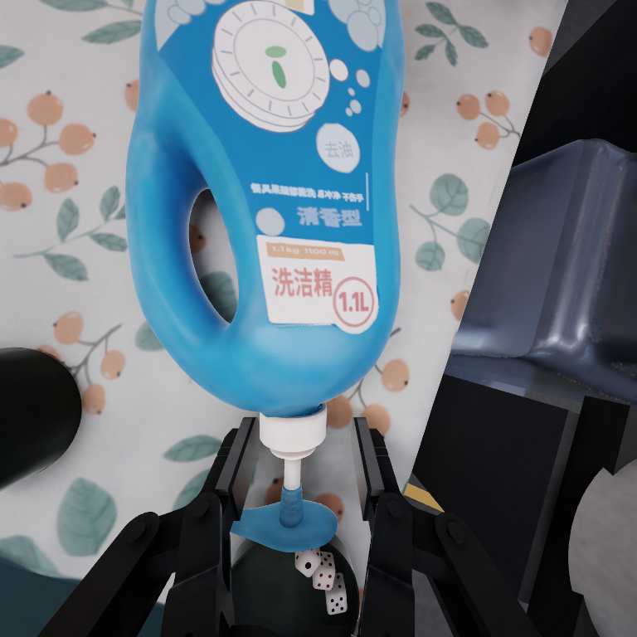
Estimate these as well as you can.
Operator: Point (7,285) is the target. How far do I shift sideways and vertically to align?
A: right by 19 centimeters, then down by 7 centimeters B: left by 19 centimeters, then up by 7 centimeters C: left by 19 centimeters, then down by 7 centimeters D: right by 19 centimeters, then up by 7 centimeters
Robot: B
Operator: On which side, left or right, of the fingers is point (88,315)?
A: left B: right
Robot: A
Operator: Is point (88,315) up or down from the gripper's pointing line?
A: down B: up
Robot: B
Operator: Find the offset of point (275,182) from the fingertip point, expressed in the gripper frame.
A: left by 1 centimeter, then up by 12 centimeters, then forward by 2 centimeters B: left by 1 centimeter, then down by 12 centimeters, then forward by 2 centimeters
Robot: A
